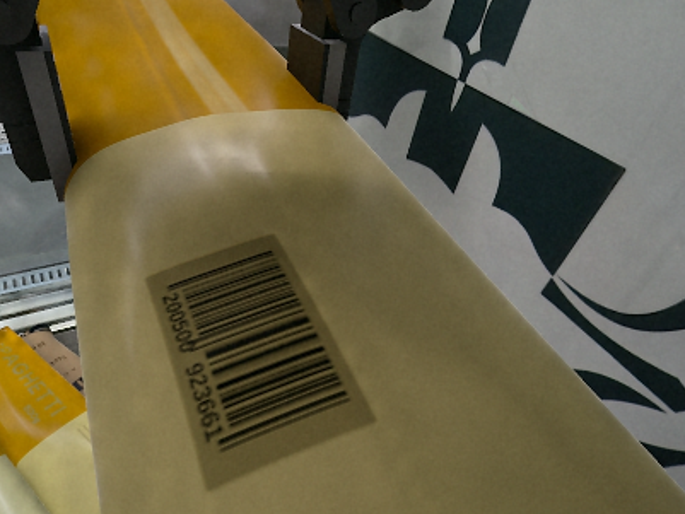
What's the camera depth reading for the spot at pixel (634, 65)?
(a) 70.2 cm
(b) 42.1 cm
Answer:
b
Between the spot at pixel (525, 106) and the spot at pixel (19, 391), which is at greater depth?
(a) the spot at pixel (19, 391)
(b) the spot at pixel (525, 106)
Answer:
b
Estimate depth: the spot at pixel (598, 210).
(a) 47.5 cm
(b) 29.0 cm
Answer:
a
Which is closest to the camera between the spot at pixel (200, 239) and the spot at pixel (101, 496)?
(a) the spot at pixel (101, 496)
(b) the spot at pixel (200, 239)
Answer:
a
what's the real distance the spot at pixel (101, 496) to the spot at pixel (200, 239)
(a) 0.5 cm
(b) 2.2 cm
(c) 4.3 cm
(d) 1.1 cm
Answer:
c
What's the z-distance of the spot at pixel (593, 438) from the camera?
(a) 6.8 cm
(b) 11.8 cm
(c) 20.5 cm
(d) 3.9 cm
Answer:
a
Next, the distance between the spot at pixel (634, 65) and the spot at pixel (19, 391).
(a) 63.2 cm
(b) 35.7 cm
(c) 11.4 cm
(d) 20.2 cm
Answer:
a
